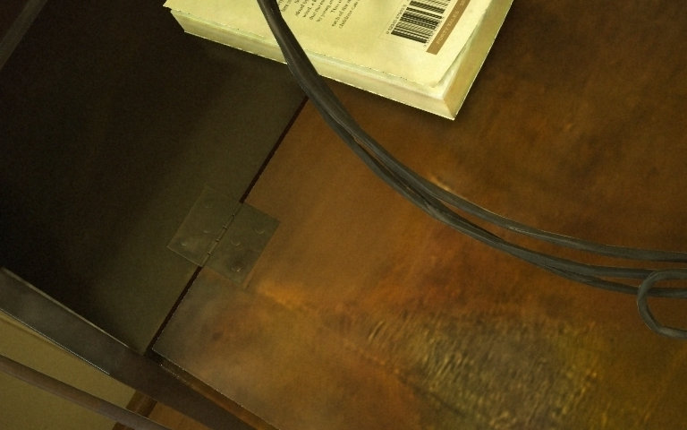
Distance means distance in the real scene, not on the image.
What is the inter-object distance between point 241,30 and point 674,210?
0.905ft

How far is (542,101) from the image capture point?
0.758 metres

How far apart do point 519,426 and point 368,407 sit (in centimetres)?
8.2

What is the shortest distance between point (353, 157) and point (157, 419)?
0.992m

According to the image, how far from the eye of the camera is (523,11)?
0.778m

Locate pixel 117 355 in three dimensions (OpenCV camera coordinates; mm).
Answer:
(-127, 79, 757)

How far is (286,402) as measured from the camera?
2.433 feet

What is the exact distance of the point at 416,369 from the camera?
72.8 centimetres

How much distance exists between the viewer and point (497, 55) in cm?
77.4

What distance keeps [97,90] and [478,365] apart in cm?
31.3

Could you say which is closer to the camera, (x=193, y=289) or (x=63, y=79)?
(x=193, y=289)

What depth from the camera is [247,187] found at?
78.9cm

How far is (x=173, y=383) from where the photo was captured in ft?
2.657

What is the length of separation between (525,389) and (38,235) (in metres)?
0.321

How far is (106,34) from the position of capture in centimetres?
87.4

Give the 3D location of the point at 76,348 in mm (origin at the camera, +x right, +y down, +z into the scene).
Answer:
(-149, 75, 750)

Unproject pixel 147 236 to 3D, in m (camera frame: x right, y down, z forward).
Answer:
(-0.117, 0.013, 0.803)

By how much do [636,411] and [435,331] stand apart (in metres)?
0.115

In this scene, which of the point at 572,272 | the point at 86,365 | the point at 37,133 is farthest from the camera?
the point at 86,365

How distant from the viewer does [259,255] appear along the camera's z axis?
773mm

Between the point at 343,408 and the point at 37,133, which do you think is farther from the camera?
the point at 37,133

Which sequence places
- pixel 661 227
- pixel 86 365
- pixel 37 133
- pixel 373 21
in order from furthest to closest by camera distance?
pixel 86 365 → pixel 37 133 → pixel 373 21 → pixel 661 227
